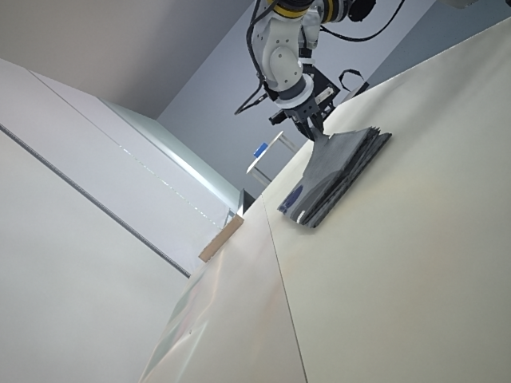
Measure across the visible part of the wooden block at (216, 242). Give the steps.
Physical size ≈ 19.8 cm
Endpoints: (201, 260), (241, 216)
Apparent size = sqrt((241 - 201)^2 + (260 - 216)^2) = 59 px
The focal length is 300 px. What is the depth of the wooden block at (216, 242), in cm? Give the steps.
Depth = focal length * physical size / apparent size = 300 * 19.8 / 59 = 100.7 cm
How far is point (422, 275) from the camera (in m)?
0.180
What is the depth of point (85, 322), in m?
0.842
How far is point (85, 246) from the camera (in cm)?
112.2
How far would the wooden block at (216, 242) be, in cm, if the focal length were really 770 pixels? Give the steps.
Depth = focal length * physical size / apparent size = 770 * 19.8 / 59 = 258.4 cm
